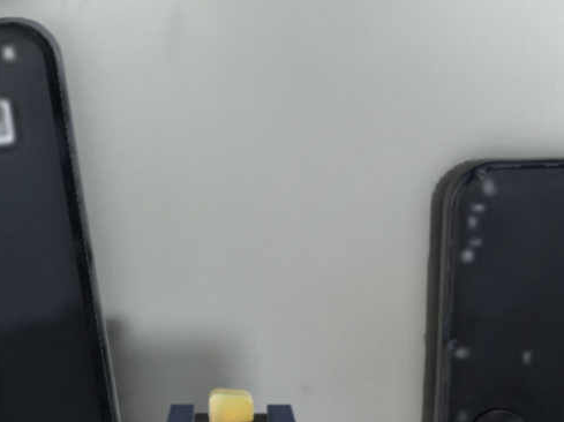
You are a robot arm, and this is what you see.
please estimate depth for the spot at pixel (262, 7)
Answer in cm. ~21 centimetres.
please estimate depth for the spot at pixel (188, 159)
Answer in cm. ~22 centimetres.
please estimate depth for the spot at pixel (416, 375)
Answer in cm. ~23 centimetres.
